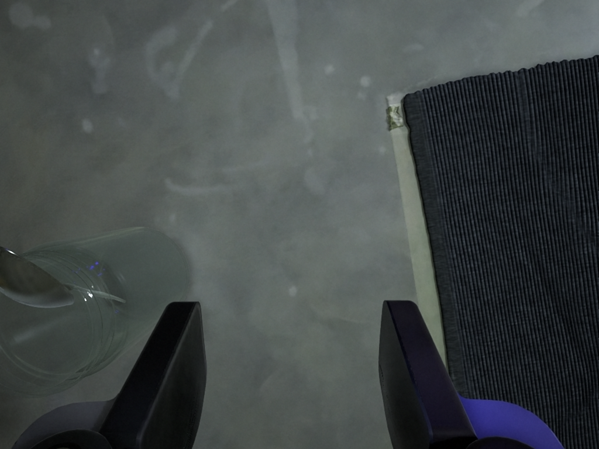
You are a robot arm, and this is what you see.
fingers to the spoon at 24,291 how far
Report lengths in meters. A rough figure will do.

0.13 meters.

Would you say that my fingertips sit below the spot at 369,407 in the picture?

No.

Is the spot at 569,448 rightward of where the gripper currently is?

Yes

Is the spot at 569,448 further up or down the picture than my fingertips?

The spot at 569,448 is further down in the picture.

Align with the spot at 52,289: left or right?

Confirmed: left.

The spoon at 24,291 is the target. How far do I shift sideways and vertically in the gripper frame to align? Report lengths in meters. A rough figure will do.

You'd move 0.11 meters left and 0.03 meters down.

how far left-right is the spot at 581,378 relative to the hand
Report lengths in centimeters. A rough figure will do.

Approximately 22 centimeters right.

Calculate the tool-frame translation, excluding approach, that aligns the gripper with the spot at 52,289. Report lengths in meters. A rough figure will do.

You'd move 0.10 meters left and 0.03 meters down.

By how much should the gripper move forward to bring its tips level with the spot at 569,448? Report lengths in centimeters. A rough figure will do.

Approximately 16 centimeters.

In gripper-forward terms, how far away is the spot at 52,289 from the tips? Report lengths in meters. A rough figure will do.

It's 0.07 meters.

